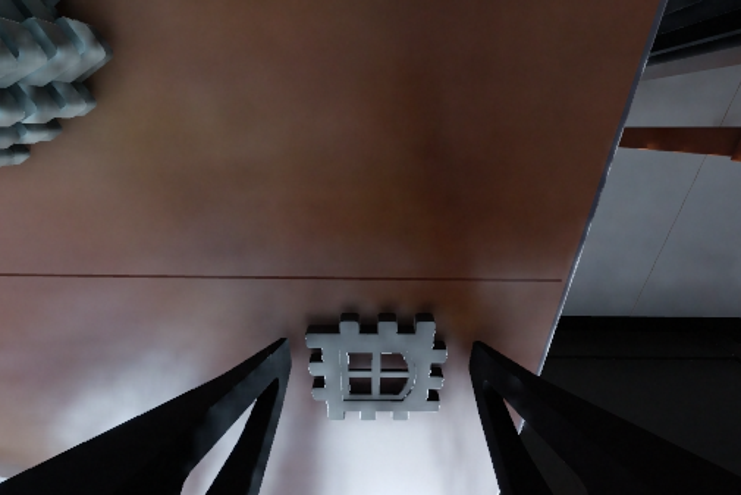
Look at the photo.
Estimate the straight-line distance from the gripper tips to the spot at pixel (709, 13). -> ~447 millimetres
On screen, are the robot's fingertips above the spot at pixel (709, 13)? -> no
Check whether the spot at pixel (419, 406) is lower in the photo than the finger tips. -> yes
